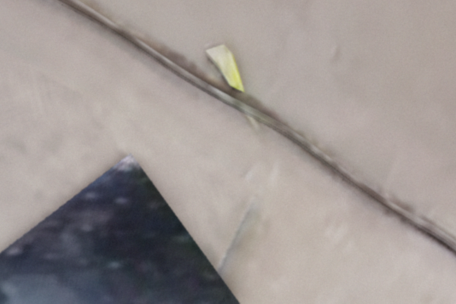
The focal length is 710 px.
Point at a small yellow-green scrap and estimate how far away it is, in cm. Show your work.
Position in the image: (227, 61)
Edges: (214, 47), (242, 85)
Size in pixels = sqrt((242 - 214)**2 + (85 - 47)**2) = 47 px
Actual size ~ 3.1 cm
Depth = focal length * actual size / size in pixels = 710 * 3.1 / 47 = 46.8 cm
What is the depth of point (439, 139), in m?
0.494
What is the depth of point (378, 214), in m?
0.472
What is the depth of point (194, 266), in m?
0.436
